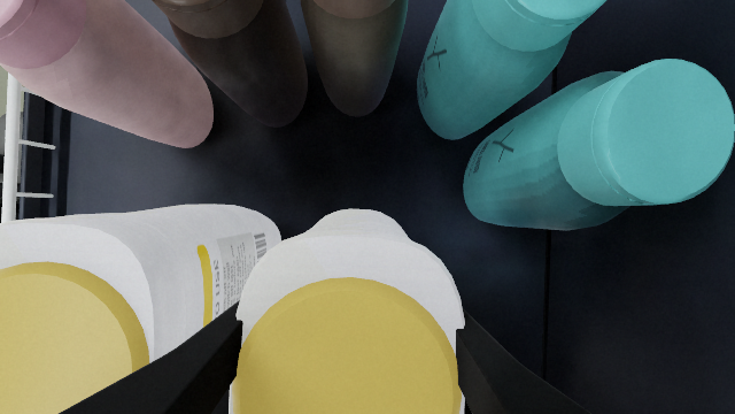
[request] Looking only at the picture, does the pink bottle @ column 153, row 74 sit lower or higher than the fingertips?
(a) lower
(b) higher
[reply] (b)
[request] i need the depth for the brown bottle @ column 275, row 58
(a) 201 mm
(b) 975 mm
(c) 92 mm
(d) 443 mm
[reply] (a)
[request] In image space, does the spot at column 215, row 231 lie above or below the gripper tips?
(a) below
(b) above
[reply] (b)
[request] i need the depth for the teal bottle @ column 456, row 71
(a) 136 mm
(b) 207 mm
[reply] (b)
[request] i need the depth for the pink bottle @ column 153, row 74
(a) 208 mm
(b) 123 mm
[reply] (a)
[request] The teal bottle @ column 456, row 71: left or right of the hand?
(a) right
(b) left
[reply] (a)
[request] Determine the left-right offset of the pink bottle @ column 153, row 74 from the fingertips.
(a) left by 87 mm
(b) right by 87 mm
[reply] (a)
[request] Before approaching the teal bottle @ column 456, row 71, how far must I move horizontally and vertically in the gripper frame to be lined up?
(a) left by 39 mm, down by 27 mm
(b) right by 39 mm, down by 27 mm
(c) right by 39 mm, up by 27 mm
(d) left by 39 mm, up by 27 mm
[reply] (c)
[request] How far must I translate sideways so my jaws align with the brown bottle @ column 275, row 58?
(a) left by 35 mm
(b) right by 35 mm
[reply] (a)
